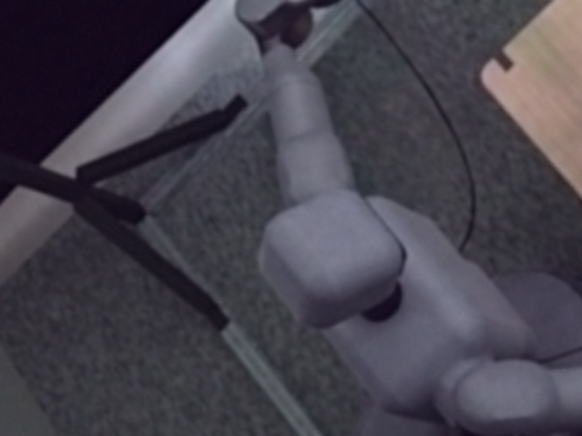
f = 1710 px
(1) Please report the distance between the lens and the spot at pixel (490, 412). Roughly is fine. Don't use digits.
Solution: Two hundred thirty centimetres.
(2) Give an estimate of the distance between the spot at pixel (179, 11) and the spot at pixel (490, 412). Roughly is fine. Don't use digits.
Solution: One hundred eighty-five centimetres.
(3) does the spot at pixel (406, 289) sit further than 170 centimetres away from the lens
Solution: Yes.
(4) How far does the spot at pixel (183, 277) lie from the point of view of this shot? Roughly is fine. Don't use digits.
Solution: Three hundred eighty-one centimetres.
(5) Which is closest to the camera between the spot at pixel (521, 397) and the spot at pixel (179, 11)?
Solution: The spot at pixel (521, 397).
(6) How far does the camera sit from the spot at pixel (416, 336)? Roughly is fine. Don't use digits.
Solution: Two hundred thirty-six centimetres.
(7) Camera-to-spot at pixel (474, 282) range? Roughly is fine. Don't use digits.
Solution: Two hundred forty-nine centimetres.
